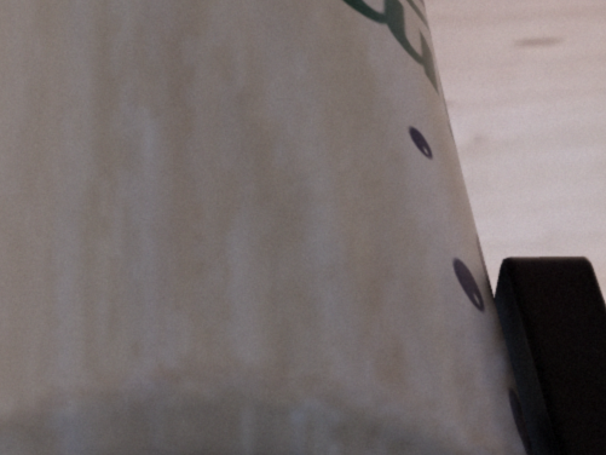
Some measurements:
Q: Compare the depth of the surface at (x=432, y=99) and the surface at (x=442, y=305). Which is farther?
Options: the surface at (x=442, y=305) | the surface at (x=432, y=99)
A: the surface at (x=432, y=99)
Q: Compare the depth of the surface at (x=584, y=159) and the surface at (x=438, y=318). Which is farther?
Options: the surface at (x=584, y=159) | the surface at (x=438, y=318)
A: the surface at (x=584, y=159)
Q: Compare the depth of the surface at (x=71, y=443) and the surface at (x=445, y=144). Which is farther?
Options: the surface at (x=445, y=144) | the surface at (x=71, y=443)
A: the surface at (x=445, y=144)
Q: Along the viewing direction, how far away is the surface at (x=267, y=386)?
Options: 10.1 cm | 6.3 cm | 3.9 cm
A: 10.1 cm
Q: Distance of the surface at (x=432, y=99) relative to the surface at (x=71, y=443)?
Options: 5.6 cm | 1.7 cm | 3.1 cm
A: 5.6 cm
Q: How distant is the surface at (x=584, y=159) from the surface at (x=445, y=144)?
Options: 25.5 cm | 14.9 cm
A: 14.9 cm
